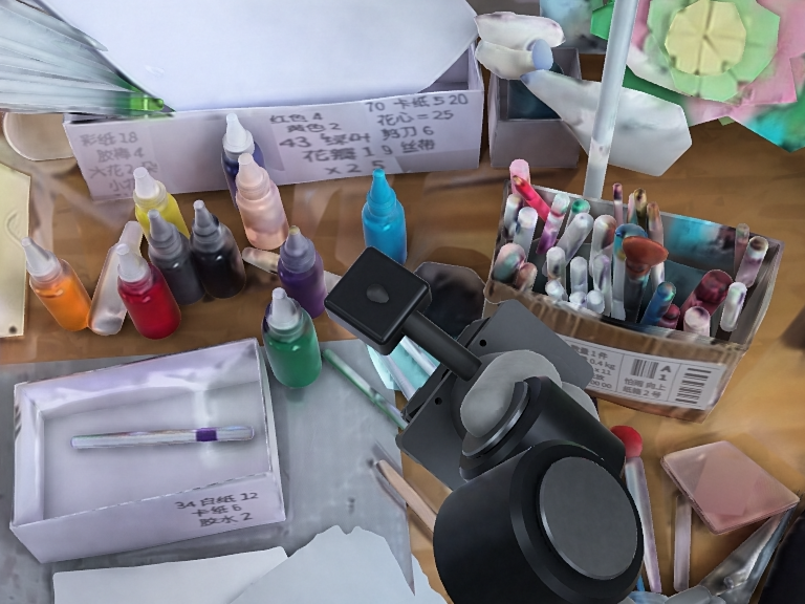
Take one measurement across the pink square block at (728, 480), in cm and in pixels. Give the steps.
True size ≈ 5.3 cm
Edge pixels: (693, 507), (754, 462)
Size in the image = √((754 − 693)² + (507 − 462)²) = 76 px
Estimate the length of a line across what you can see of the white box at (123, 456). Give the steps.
True size ≈ 17.6 cm
Edge pixels: (12, 478), (274, 427)
Size in the image = √((274 − 12)² + (478 − 427)²) = 267 px
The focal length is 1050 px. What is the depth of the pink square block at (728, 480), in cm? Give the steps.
Depth = focal length × true size ÷ size in the image = 1050 × 5.3 ÷ 76 = 73.2 cm
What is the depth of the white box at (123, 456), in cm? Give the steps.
Depth = focal length × true size ÷ size in the image = 1050 × 17.6 ÷ 267 = 69.2 cm
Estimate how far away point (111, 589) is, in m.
0.70
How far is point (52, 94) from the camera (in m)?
0.77
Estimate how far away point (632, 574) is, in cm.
38.9
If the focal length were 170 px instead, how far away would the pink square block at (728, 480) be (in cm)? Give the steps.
Depth = focal length × true size ÷ size in the image = 170 × 5.3 ÷ 76 = 11.9 cm
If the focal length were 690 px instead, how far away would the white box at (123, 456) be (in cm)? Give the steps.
Depth = focal length × true size ÷ size in the image = 690 × 17.6 ÷ 267 = 45.5 cm
